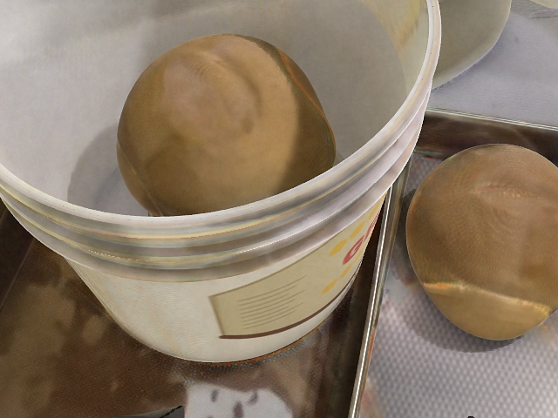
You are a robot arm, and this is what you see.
Could you estimate how far the golden roll seen at x=504, y=201 is from the camera (millimetres)? Just the number.
402
I'm checking: point x=275, y=111 further than 300 mm from the camera? Reply YES or NO.
YES
Point x=117, y=279 and point x=337, y=390: which of them is farther from the lens?
point x=337, y=390
How far is point x=117, y=279 to the golden roll seen at x=504, y=201 (millimetres)? Just the number.
209
Which of point x=216, y=92 and point x=431, y=320 is the camera farther from?
point x=431, y=320
distance from camera to point x=157, y=320 (millimetres)? Just the number.
373
What's the 3D distance point x=431, y=320 to point x=337, y=390 (millimetres)? Just the number.
70
How far is point x=30, y=391 from me, looking through this camera (millimetres)? Just the number.
426
